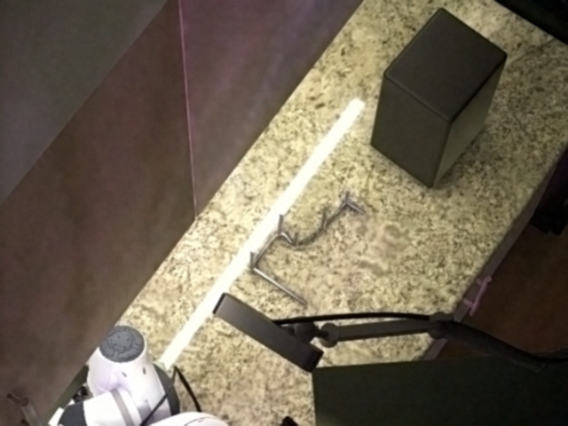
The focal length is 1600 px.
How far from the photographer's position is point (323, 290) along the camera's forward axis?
275.3cm

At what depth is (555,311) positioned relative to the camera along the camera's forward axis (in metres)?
3.653

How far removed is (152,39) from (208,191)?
1.875ft

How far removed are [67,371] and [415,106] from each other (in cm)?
82.7

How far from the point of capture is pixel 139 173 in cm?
180.8

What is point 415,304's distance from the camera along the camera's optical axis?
2.748 m

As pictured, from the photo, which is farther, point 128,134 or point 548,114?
point 548,114

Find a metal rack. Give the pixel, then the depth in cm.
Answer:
[255, 261], 276.0 cm

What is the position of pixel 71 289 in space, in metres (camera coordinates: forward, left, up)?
(1.837, 0.244, -0.088)

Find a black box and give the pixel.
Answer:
[467,67]

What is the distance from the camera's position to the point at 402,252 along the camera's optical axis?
278.1 centimetres

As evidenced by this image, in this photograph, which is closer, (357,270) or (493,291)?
(357,270)

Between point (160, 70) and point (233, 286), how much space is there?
44.40 inches

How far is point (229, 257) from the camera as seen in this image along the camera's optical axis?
277.0 centimetres

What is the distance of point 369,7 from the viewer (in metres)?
2.948

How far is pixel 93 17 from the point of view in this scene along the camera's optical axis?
129.4 centimetres

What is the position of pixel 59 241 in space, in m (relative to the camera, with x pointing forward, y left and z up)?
(1.695, 0.237, -0.031)

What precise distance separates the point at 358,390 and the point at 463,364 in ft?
0.590

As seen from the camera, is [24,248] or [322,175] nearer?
[24,248]
